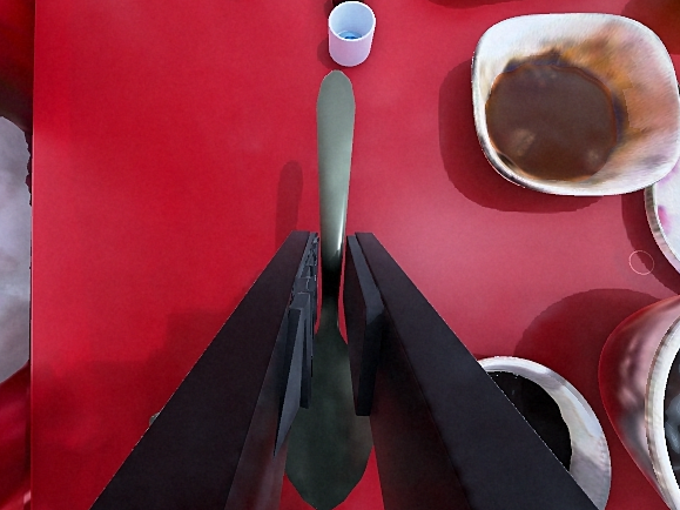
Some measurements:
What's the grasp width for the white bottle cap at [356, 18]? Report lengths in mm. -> For the white bottle cap at [356, 18], the width is 28 mm.
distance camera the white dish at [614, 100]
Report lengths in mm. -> The white dish at [614, 100] has a depth from the camera of 136 mm.
